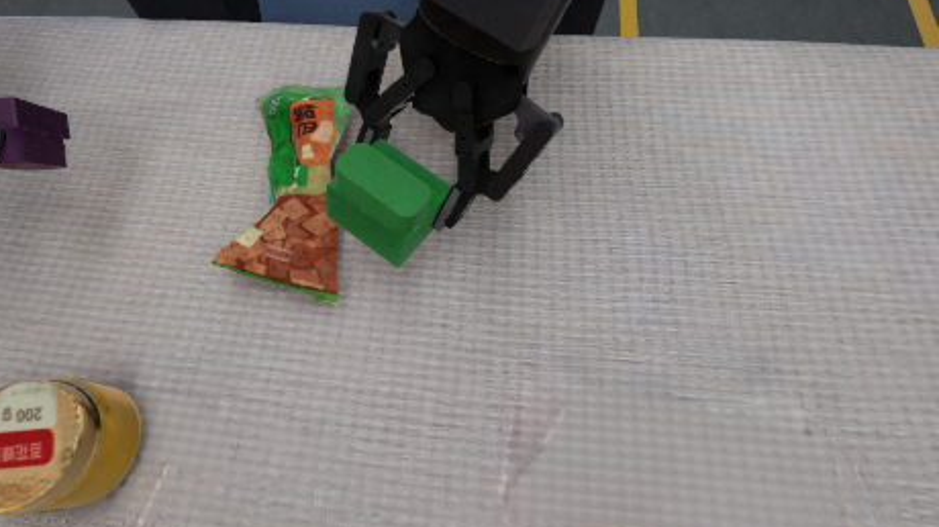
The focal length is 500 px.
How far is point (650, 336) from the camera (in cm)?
37.9
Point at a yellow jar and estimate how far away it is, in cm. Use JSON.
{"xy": [88, 491], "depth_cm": 32.3}
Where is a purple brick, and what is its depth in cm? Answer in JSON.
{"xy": [23, 135], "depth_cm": 31.5}
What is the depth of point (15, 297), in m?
0.421
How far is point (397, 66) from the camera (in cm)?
50.2
